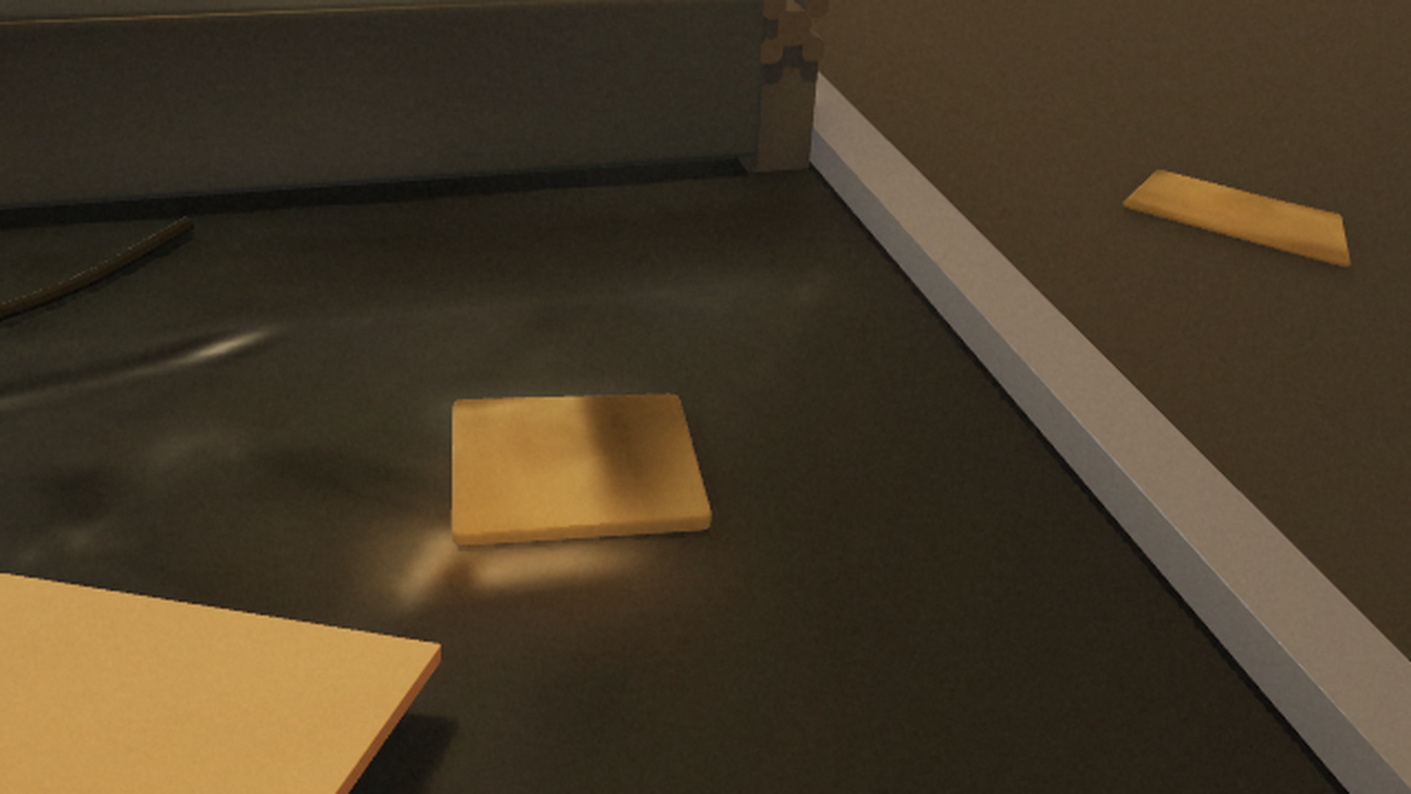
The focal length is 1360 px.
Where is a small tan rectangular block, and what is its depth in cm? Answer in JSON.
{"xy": [545, 497], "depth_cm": 27.2}
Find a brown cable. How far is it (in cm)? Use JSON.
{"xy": [49, 294], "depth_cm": 33.3}
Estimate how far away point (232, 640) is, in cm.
20.2
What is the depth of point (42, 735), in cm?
18.0
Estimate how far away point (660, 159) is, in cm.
40.8
